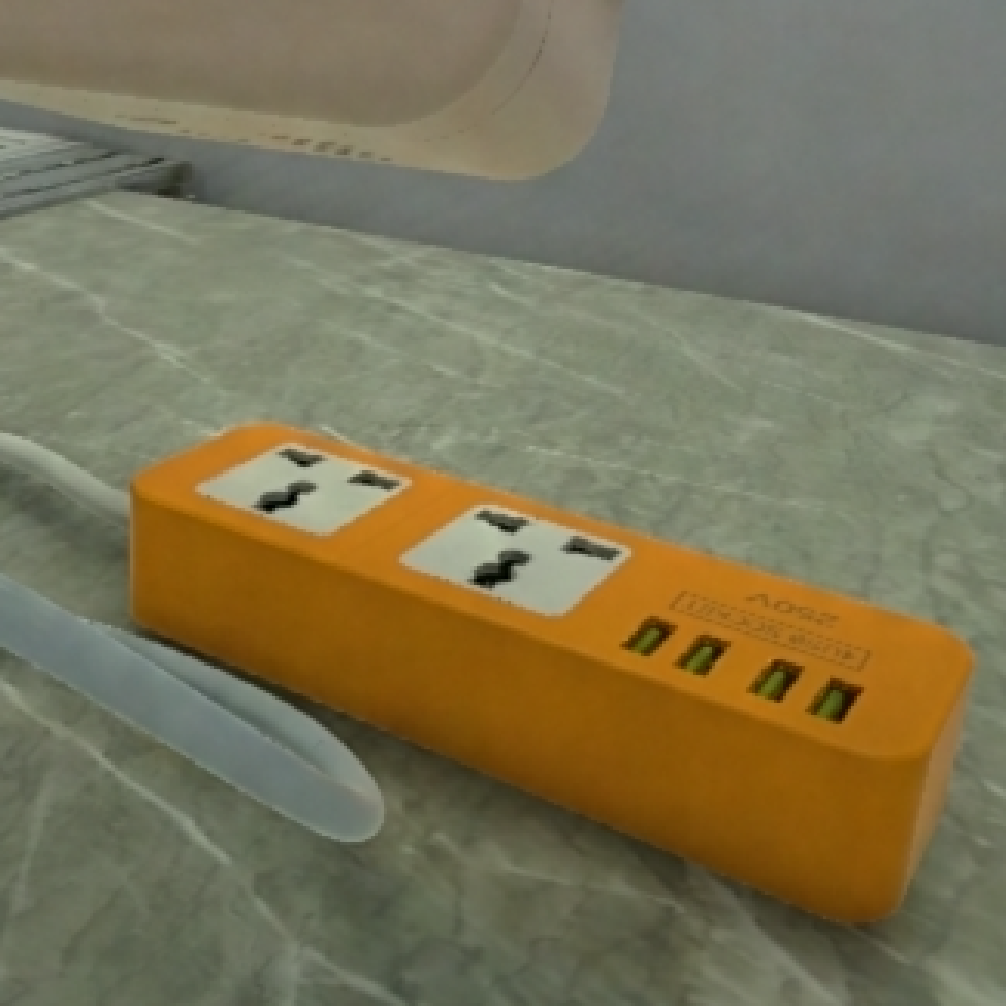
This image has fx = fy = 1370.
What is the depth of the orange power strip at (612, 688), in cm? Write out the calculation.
True span ≈ 15.6 cm
Edges: (130, 540), (946, 791)
Span in pixels = sqrt((946 - 130)^2 + (791 - 540)^2) = 854 px
Distance from the camera = focal length * true span / span in pixels = 1370 * 15.6 / 854 = 25.0 cm
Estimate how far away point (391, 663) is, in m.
0.250
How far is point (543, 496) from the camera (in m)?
0.359
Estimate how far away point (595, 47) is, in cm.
11.4
